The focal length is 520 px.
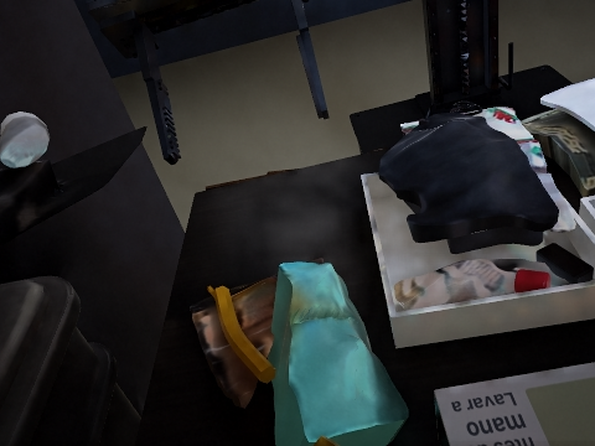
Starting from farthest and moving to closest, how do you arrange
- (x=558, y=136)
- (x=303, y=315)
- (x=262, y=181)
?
1. (x=262, y=181)
2. (x=558, y=136)
3. (x=303, y=315)

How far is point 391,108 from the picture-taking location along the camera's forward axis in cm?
129.8

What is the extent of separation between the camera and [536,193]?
35.1cm

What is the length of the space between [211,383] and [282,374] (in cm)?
6.5

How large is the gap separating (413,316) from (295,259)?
0.134 m

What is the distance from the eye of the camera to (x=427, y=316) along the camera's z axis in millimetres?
311

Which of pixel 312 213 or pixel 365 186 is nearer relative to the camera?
pixel 365 186

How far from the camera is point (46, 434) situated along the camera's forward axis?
1.130 ft

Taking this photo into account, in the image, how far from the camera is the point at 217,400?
331 millimetres

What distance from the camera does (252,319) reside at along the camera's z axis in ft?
1.139

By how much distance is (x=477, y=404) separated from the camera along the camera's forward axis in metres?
0.242

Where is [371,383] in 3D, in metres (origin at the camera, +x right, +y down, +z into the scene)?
(0.039, 0.085, 0.273)

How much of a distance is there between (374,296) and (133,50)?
9.61 inches

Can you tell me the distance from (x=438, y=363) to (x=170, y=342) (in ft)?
0.626

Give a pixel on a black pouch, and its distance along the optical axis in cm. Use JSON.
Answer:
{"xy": [492, 192], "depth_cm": 35.4}

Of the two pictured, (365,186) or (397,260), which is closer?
(397,260)

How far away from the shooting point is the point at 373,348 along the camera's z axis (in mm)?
334

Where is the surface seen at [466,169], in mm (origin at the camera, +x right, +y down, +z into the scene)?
(121, -39, 372)
